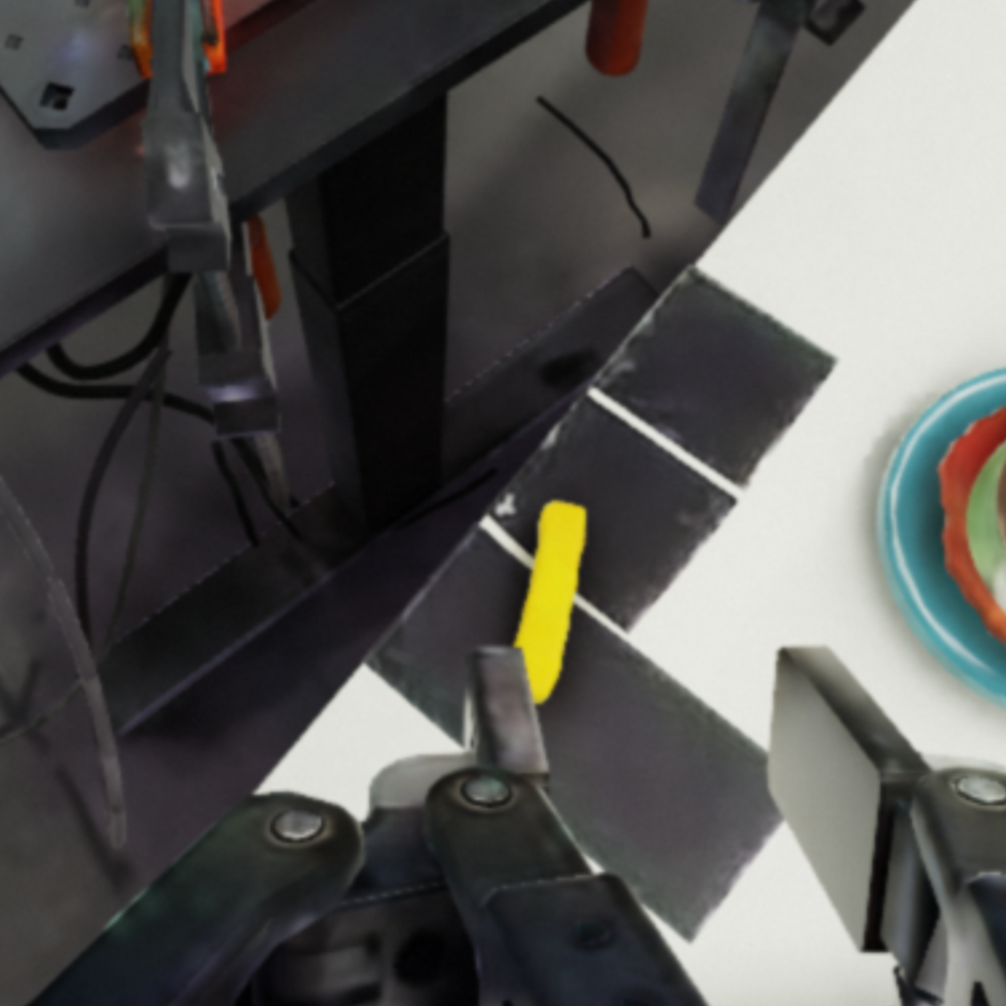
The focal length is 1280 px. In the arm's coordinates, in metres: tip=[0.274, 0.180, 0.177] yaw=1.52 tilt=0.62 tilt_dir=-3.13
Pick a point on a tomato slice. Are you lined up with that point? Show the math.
Tomato slice: pixel (956, 539)
Spot straight below the gripper: (548, 818)
Gap right in the image ≈ 0.101 m
Gap up in the image ≈ 0.065 m
Image right, in the arm's axes = (cos(yaw), sin(yaw)) = (cos(1.52), sin(1.52)) = (0.051, 0.999)
Image up, in the arm's axes = (-sin(yaw), cos(yaw)) = (-0.999, 0.051)
Move = gap right × image right + gap up × image up = 0.101 × (0.051, 0.999) + 0.065 × (-0.999, 0.051) = (-0.060, 0.104) m
Goal = tip + move = (0.274, 0.180) + (-0.060, 0.104) = (0.214, 0.284) m
Distance to move = √((-0.060)² + 0.104²) = 0.120 m
Lined up (within 0.02 m)? 0.120 ≥ 0.02, so no
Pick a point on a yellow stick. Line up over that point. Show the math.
Yellow stick: pixel (549, 630)
Spot straight below the gripper: (548, 818)
Gap right in the image ≈ 0.001 m
Gap up in the image ≈ 0.045 m
Image right, in the arm's axes = (cos(yaw), sin(yaw)) = (cos(1.52), sin(1.52)) = (0.051, 0.999)
Image up, in the arm's axes = (-sin(yaw), cos(yaw)) = (-0.999, 0.051)
Move = gap right × image right + gap up × image up = 0.001 × (0.051, 0.999) + 0.045 × (-0.999, 0.051) = (-0.045, 0.003) m
Goal = tip + move = (0.274, 0.180) + (-0.045, 0.003) = (0.229, 0.183) m
Distance to move = √((-0.045)² + 0.003²) = 0.045 m
Lined up already (within 0.02 m)? 0.045 ≥ 0.02, so no
